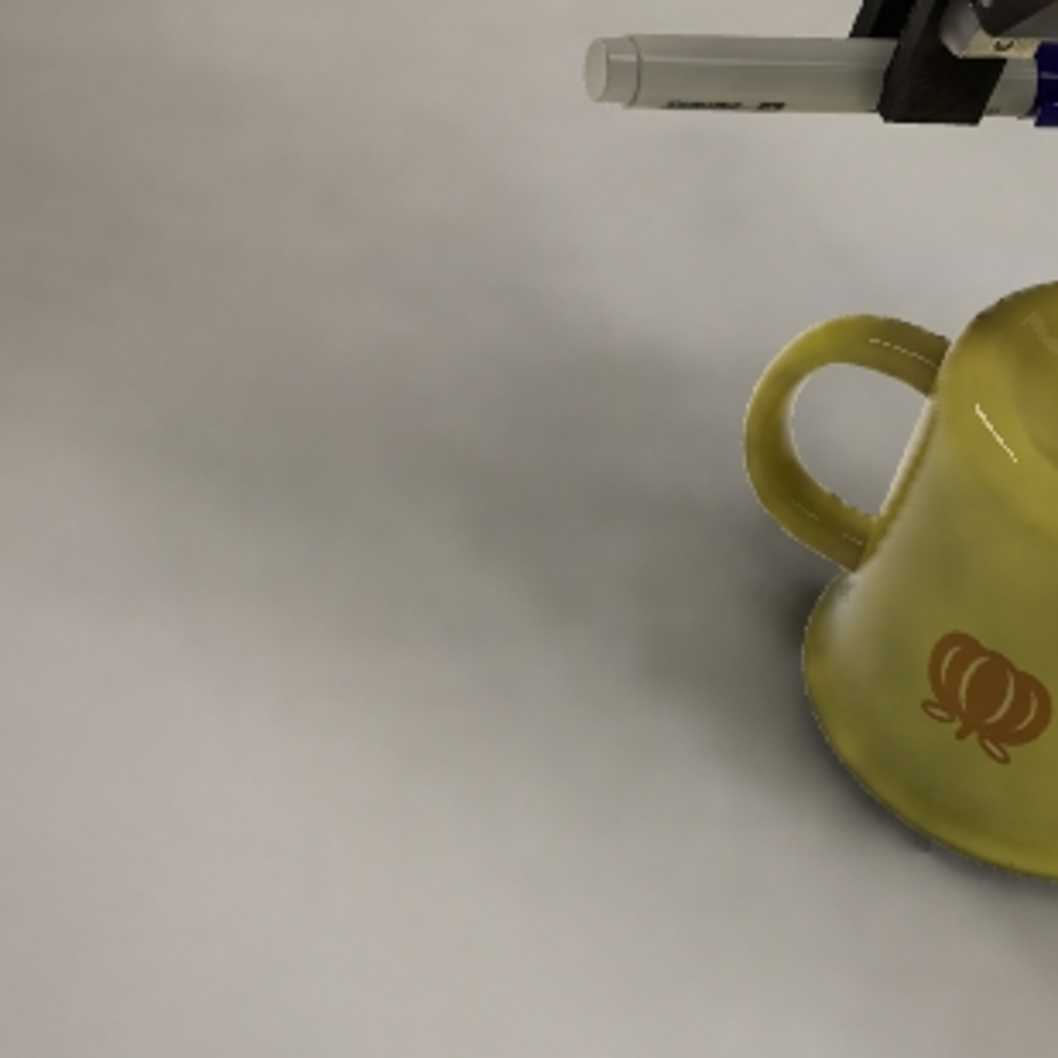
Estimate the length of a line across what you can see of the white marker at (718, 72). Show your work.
Physical size: about 6.0 cm
Edge pixels: (582, 70), (883, 76)
Apparent size = sqrt((883 - 582)^2 + (76 - 70)^2) = 301 px
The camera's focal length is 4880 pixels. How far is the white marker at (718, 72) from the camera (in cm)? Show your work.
Depth = focal length * physical size / apparent size = 4880 * 6.0 / 301 = 97.3 cm
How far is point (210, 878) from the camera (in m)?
0.92
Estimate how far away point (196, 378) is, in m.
1.01
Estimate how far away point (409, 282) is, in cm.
105.1
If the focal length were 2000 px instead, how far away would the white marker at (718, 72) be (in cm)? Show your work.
Depth = focal length * physical size / apparent size = 2000 * 6.0 / 301 = 39.9 cm
